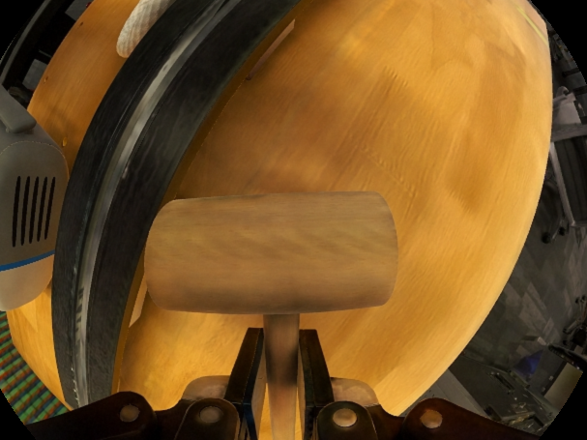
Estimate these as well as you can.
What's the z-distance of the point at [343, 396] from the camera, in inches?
Approx. 2 inches
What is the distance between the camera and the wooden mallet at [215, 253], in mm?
Approx. 49 millimeters
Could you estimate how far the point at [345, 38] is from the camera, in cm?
Approx. 13 centimeters
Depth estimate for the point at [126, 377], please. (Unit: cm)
Approx. 16 centimeters
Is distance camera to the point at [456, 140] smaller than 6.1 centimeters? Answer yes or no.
No
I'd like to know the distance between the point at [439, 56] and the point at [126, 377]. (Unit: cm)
Approx. 44 centimeters
